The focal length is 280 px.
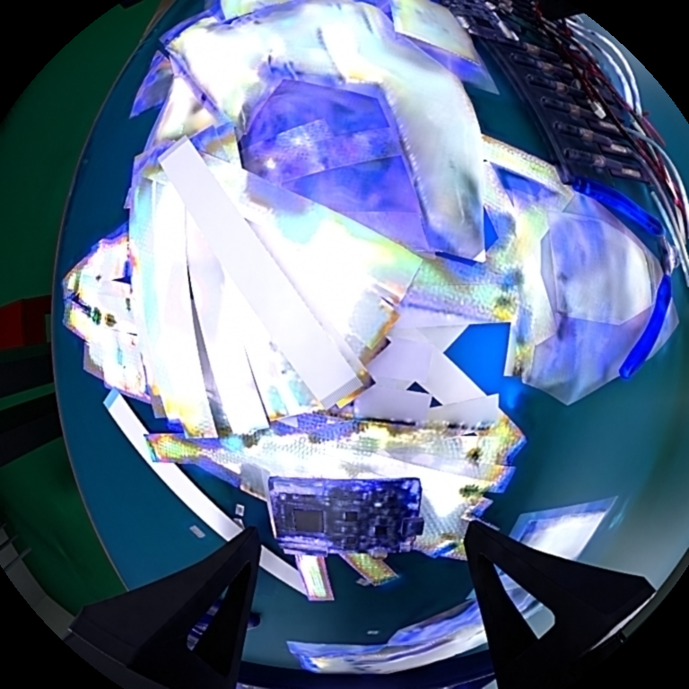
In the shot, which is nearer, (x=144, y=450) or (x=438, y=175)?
(x=438, y=175)

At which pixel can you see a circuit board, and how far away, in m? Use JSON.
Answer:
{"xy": [330, 507], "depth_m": 0.099}

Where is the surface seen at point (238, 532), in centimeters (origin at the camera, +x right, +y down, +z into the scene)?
(-4.9, 8.7, 10.4)

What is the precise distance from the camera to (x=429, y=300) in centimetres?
9.3

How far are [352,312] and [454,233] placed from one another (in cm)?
4.2

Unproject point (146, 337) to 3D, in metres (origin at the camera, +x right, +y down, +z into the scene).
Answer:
(-0.074, -0.003, 0.088)

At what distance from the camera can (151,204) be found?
3.18 inches

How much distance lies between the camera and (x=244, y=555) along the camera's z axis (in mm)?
73

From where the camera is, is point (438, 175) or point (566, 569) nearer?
point (566, 569)

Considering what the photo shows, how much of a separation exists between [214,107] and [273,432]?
139 mm

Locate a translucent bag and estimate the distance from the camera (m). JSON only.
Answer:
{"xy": [584, 287], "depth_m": 0.092}

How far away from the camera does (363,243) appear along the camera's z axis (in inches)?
3.19

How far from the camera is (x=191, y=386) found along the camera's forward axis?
0.289 feet

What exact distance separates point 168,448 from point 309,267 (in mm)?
95

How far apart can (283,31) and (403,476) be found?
7.85 inches

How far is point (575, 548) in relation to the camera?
11.3cm

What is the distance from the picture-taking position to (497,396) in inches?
3.85

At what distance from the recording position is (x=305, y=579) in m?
0.11
